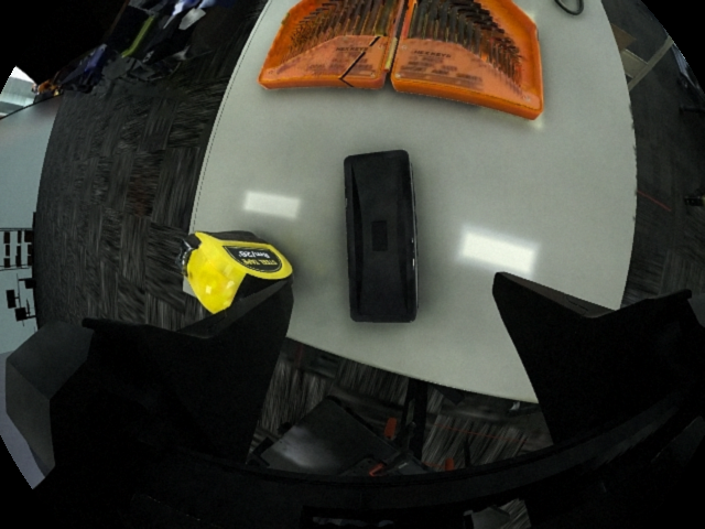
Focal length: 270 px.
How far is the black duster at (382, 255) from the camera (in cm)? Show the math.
True size ≈ 12.2 cm
Edge pixels: (378, 152), (385, 322)
Size in the image = √((385 − 378)² + (322 − 152)²) = 170 px
Distance from the camera = focal length × true size ÷ size in the image = 270 × 12.2 ÷ 170 = 19.4 cm
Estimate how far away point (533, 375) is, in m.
0.07
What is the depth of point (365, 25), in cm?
19.1
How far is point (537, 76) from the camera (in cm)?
15.6
